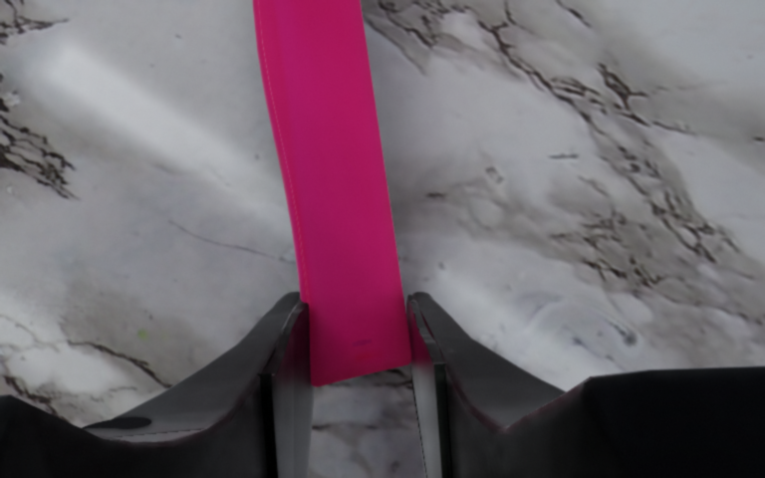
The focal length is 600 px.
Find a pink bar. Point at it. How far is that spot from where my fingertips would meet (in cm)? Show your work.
Where the fingertips would meet: at (354, 294), depth ~ 14.0 cm
Pink bar: at (289, 42), depth ~ 14.4 cm
Ahead = object depth - fingertip depth = 14.4 - 14.0 = 0.4 cm
Right of the fingertips ~ -1.6 cm
Down from the fingertips ~ -6.0 cm
Distance = sqrt(ahead**2 + right**2 + down**2) = sqrt(0.4**2 + (-1.6)**2 + (-6.0)**2) = 6.2 cm
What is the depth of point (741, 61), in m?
0.196
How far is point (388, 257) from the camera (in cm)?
14.5
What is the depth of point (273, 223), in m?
0.193
